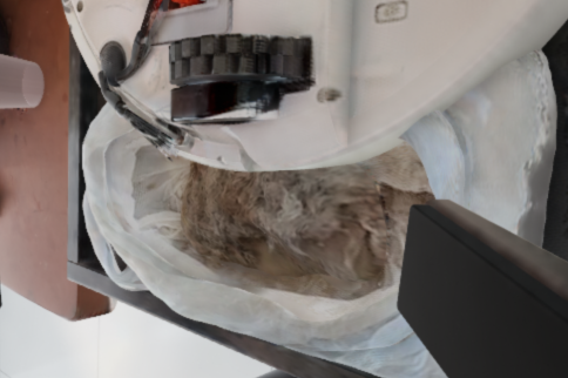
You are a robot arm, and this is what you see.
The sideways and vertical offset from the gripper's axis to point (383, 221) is 0.103 metres right and 0.060 metres down.
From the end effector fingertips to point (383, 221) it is 0.243 metres.
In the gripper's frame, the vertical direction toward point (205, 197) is down.
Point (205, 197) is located 0.289 metres from the end effector's fingertips.
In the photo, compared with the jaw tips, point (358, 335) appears lower.
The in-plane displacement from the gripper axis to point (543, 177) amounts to 0.153 metres right and 0.020 metres down.
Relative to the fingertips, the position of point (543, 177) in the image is higher.
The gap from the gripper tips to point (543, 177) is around 0.212 metres.
